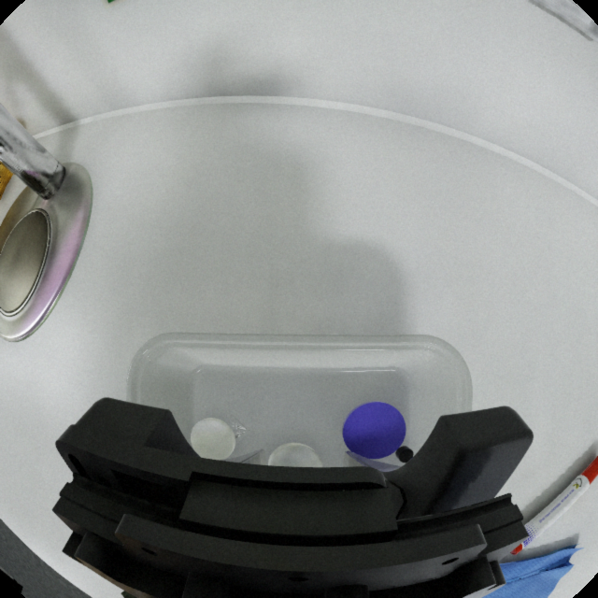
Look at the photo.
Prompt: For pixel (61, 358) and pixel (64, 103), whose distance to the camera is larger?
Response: pixel (64, 103)

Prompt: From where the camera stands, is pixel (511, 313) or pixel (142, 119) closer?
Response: pixel (511, 313)

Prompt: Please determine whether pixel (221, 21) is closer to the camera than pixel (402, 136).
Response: yes

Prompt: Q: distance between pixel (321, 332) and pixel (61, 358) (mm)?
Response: roughly 224 mm

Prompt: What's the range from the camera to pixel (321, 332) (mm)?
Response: roughly 176 mm

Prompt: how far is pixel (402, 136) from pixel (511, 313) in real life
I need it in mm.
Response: roughly 177 mm

